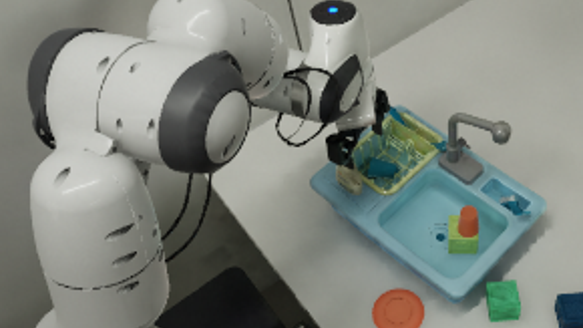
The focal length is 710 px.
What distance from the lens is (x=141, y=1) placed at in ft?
4.23

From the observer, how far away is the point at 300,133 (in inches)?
64.12

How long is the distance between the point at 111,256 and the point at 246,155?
96.8cm

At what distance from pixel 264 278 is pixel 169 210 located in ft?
1.71

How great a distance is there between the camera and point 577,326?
120.9 centimetres

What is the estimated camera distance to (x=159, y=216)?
1684 mm

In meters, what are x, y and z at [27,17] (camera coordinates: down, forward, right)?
(-0.236, 1.197, -0.419)

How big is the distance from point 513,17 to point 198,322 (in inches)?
42.00

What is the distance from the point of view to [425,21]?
68.99 inches

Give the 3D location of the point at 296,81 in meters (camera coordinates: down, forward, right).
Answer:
(-0.116, 1.007, 0.009)

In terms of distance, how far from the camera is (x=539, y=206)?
1.29 meters

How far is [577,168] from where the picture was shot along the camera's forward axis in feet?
4.71

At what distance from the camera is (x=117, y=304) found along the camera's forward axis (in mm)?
691

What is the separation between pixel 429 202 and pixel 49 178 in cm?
91.1
